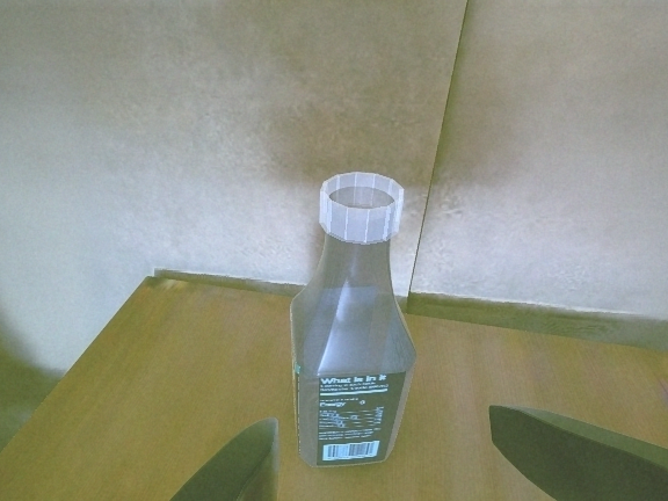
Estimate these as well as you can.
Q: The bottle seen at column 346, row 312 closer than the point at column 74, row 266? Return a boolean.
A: True
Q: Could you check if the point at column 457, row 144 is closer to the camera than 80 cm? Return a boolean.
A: True
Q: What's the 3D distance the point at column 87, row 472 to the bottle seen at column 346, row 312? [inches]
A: Roughly 8.4 in.
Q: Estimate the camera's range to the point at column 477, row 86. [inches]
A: Roughly 11.5 in.
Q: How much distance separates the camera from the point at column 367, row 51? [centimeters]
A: Roughly 27.6 cm.
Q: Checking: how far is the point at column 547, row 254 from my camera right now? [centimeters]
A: Roughly 37.5 cm.
